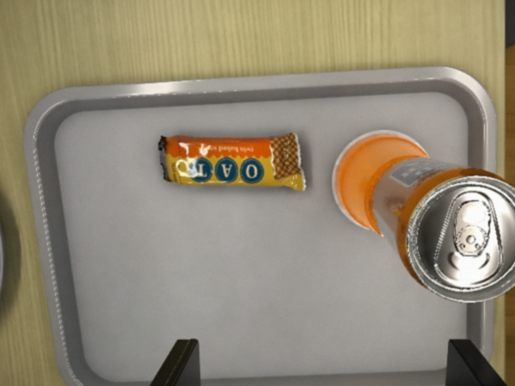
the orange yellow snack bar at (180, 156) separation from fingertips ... 259 mm
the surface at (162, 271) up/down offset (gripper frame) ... down: 54 mm
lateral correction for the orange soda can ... right: 56 mm
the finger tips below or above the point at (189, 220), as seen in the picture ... below
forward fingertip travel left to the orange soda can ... 26 mm
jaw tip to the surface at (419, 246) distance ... 59 mm
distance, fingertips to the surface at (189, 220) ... 277 mm
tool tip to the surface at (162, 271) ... 294 mm
